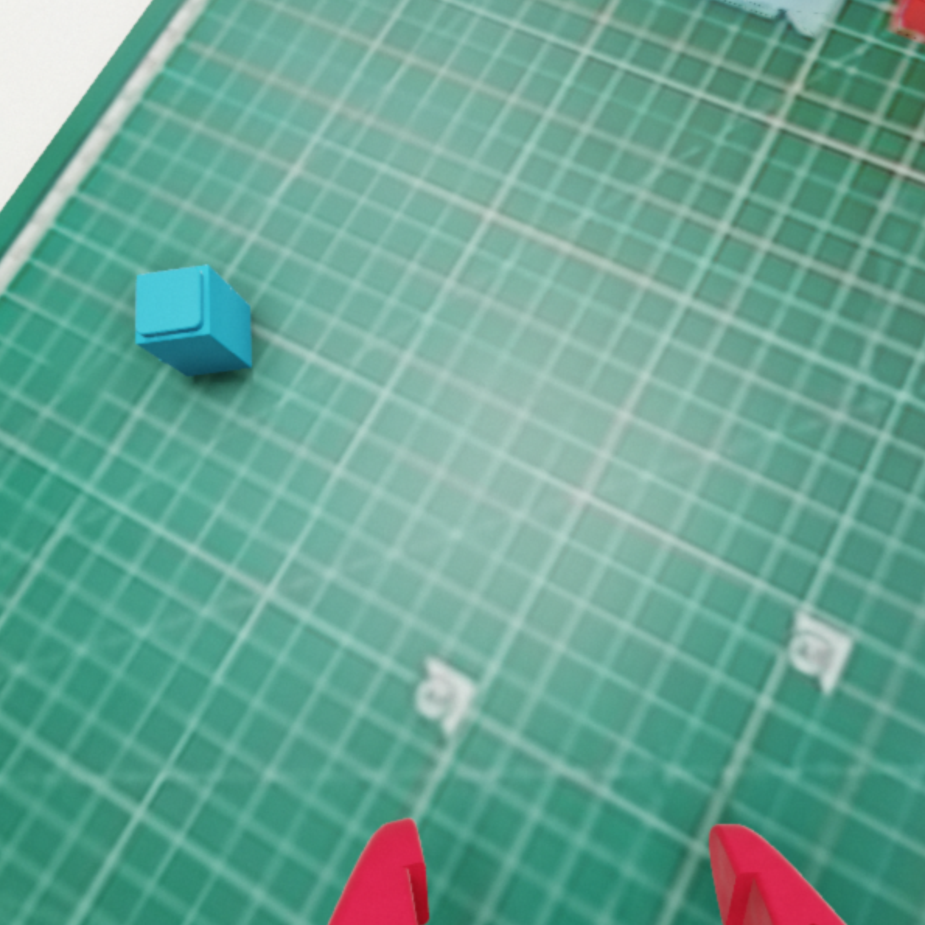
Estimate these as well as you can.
How far apart sideways are the gripper tips and the blue block located at (168,311), and in what direction, in m? Answer in a sentence.
Centering the tool tip on the blue block located at (168,311) calls for a sideways translation of 0.079 m to the left.
how far up or down should you move the gripper, in its own frame, to line up on the blue block located at (168,311), in m? Answer in a sentence.
The TCP, moving up or down in the tool frame to center on the blue block located at (168,311), needs to go 0.052 m up.
Robot, how far forward along the approach axis is the blue block located at (168,311) from your fingertips, in m? Answer in a sentence.
The fingertips would draw level with the blue block located at (168,311) after a forward move of 0.077 m.
